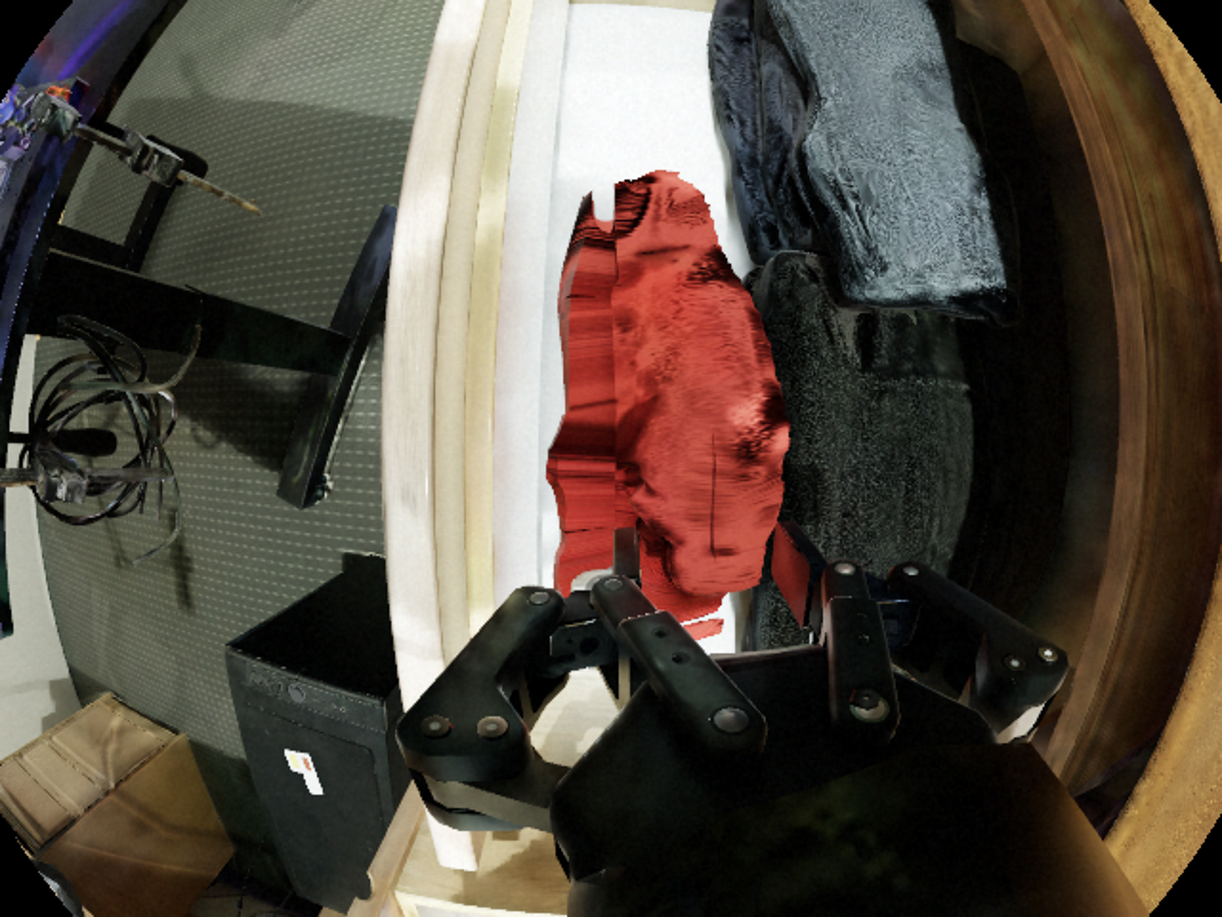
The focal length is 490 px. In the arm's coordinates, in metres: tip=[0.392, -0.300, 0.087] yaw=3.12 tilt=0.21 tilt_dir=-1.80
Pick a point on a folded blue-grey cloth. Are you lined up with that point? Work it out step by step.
Folded blue-grey cloth: pixel (865, 73)
Spot straight below the gripper: (675, 509)
Error right in the picture ≈ 0.128 m
Error up in the picture ≈ 0.259 m
Picture right, in the arm's axes = (cos(yaw), sin(yaw)) = (cos(3.12), sin(3.12)) = (-1.000, 0.022)
Picture up, in the arm's axes = (-sin(yaw), cos(yaw)) = (-0.022, -1.000)
Move = error right * picture right + error up * picture up = 0.128 * (-1.000, 0.022) + 0.259 * (-0.022, -1.000) = (-0.134, -0.256) m
Target = tip + move = (0.392, -0.300) + (-0.134, -0.256) = (0.258, -0.556) m
Length of the move = sqrt((-0.134)^2 + (-0.256)^2) = 0.289 m
Lined up (within 0.02 m)? 0.289 >= 0.02, so no
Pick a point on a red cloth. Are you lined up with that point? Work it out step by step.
Red cloth: pixel (667, 367)
Spot straight below the gripper: (675, 509)
Error right in the picture ≈ -0.001 m
Error up in the picture ≈ 0.071 m
Picture right, in the arm's axes = (cos(yaw), sin(yaw)) = (cos(3.12), sin(3.12)) = (-1.000, 0.022)
Picture up, in the arm's axes = (-sin(yaw), cos(yaw)) = (-0.022, -1.000)
Move = error right * picture right + error up * picture up = -0.001 * (-1.000, 0.022) + 0.071 * (-0.022, -1.000) = (-0.001, -0.071) m
Target = tip + move = (0.392, -0.300) + (-0.001, -0.071) = (0.391, -0.371) m
Length of the move = sqrt((-0.001)^2 + (-0.071)^2) = 0.071 m
Lined up (within 0.02 m)? 0.071 >= 0.02, so no
